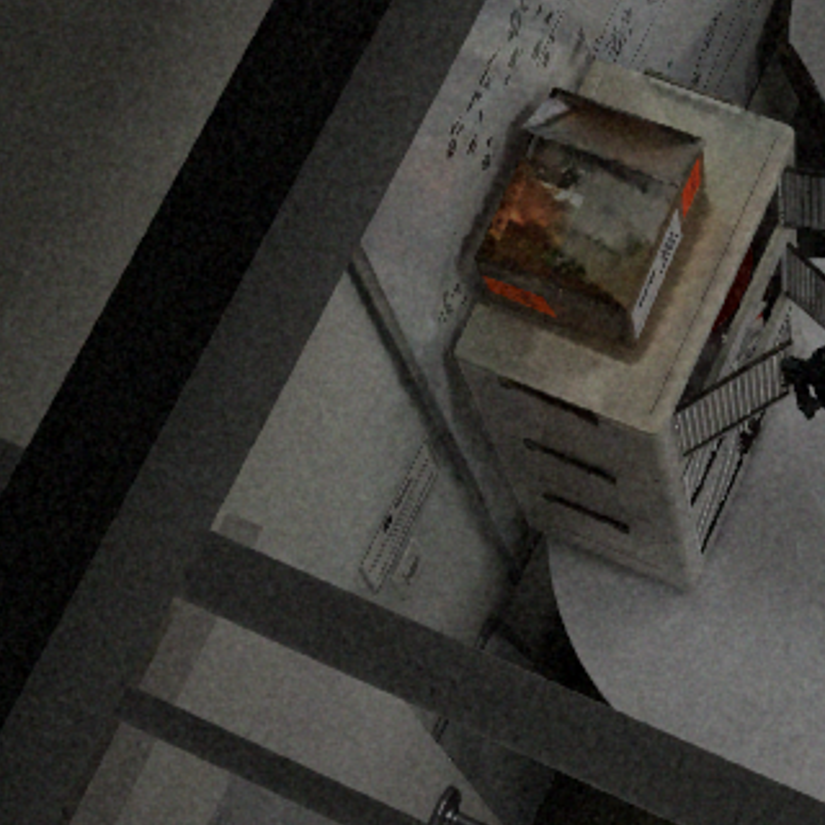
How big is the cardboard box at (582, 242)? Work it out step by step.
Real size ≈ 29.3 cm
Opposite edges: (553, 324), (629, 113)
Apparent size = sqrt((629 - 553)^2 + (324 - 113)^2) = 224 px
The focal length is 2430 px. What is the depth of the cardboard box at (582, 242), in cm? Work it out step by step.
Depth = focal length * real size / apparent size = 2430 * 29.3 / 224 = 317.9 cm
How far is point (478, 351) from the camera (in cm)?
320.7
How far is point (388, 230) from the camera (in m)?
2.840
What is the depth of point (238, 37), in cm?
228.1
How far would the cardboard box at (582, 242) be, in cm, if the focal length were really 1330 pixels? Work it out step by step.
Depth = focal length * real size / apparent size = 1330 * 29.3 / 224 = 174.0 cm
